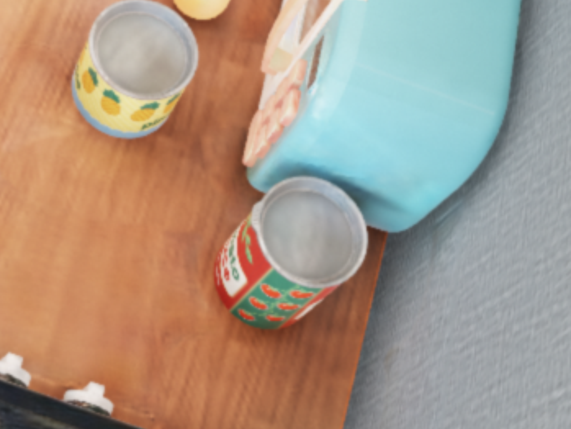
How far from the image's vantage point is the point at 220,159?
0.822 m

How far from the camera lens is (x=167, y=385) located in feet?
2.477

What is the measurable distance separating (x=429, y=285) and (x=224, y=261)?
0.389 ft

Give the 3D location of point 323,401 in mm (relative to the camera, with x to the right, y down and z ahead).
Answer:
(22, 111, 785)

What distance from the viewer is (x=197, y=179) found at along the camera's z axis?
811mm

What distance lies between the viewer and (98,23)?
765 millimetres

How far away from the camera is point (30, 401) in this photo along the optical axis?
0.679 meters

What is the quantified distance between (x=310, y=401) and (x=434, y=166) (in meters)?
0.161

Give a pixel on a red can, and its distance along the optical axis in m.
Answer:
(254, 275), 0.737 m

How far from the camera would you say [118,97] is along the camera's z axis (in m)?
0.759

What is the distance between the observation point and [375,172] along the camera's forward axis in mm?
746

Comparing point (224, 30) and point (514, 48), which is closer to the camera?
point (514, 48)

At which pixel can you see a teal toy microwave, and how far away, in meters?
[380, 76], 0.701 meters

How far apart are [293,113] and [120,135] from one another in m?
0.124

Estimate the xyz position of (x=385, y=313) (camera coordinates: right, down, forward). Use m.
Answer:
(0.061, 0.061, 0.818)

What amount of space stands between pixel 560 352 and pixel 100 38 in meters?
0.338

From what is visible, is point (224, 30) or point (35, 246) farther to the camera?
point (224, 30)

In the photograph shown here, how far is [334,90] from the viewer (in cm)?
70.1
